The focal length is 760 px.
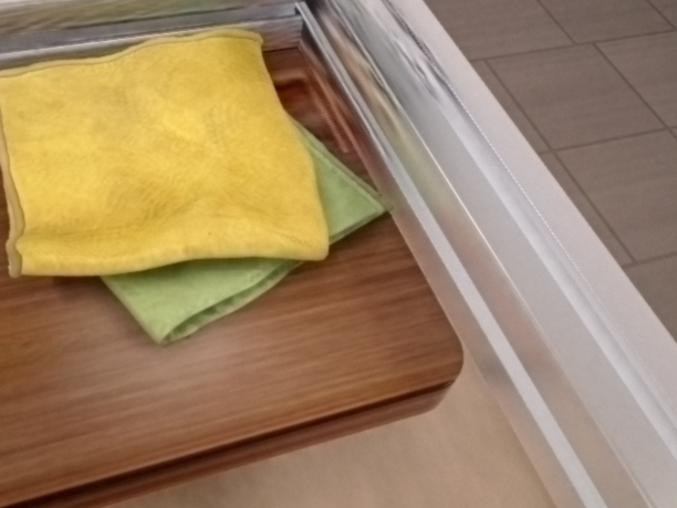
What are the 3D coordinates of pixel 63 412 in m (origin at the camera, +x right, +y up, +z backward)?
(-0.081, -0.047, -0.217)

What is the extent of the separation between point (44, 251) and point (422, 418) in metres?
0.229

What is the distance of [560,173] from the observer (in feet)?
5.288

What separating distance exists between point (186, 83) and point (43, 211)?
7.5 cm

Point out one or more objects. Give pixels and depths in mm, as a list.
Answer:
- yellow cloth (215,187): 253 mm

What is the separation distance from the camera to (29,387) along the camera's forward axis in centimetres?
22.0

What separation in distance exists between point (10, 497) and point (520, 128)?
1.588 m

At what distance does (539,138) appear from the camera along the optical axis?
5.469 ft

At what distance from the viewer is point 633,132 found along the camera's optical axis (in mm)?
1731

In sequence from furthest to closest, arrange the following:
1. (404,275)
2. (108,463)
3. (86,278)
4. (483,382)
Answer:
(483,382) > (404,275) > (86,278) > (108,463)

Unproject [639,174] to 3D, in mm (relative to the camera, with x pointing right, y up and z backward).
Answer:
(626, 166, -1649)

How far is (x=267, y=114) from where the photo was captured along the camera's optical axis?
0.273m

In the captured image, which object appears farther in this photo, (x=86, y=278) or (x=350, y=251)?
(x=350, y=251)

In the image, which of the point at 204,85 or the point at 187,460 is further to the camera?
the point at 204,85

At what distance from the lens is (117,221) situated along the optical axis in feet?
0.781

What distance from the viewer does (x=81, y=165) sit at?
250 mm

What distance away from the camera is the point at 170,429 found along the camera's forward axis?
0.722 ft

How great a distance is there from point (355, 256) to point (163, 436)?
9.4 cm
